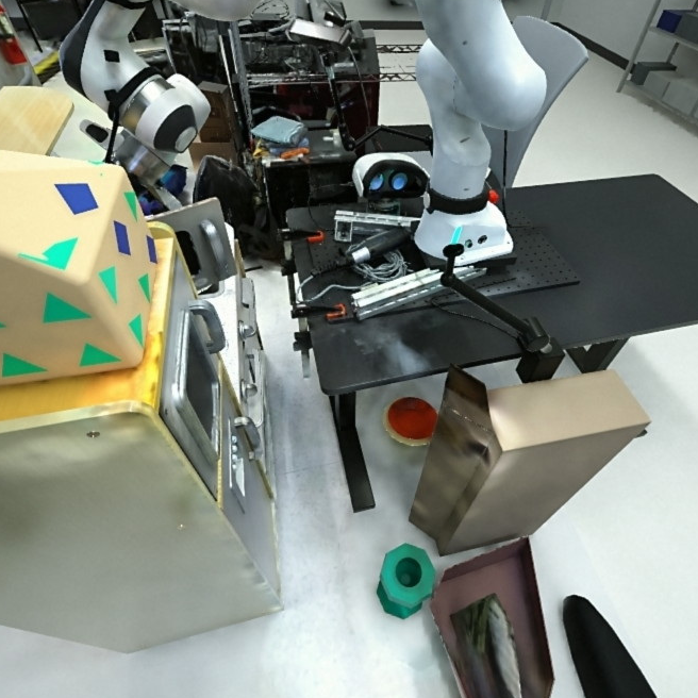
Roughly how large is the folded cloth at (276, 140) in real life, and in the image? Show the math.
Actual span ≈ 24.1 cm
Endpoints: (251, 143), (306, 137)
Span in the image = √((306 − 251)² + (143 − 137)²) = 55 px
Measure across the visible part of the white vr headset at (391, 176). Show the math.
Actual span ≈ 10.5 cm
Endpoints: (391, 153), (391, 197)
Span in the image = 197 − 153 = 44 px
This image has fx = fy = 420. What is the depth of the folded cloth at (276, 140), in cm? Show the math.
Depth = focal length × actual span / span in the image = 420 × 24.1 / 55 = 184.0 cm
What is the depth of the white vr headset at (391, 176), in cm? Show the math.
Depth = focal length × actual span / span in the image = 420 × 10.5 / 44 = 100.2 cm
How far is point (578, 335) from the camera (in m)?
0.880
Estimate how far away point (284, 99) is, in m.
2.314
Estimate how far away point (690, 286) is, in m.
1.008
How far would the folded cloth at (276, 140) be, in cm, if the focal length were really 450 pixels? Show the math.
Depth = focal length × actual span / span in the image = 450 × 24.1 / 55 = 197.2 cm
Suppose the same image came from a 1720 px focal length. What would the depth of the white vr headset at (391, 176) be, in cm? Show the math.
Depth = focal length × actual span / span in the image = 1720 × 10.5 / 44 = 410.5 cm
